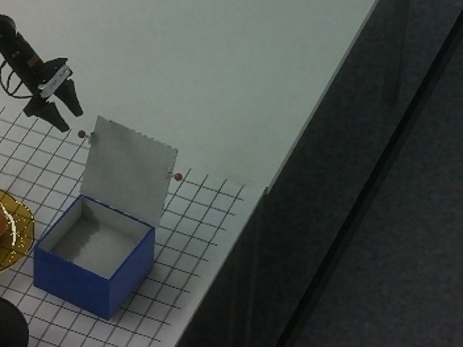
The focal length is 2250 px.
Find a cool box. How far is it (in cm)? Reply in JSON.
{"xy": [116, 247], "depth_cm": 451.9}
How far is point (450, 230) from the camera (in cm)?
573.6
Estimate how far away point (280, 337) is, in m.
5.333
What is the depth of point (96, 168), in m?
4.513
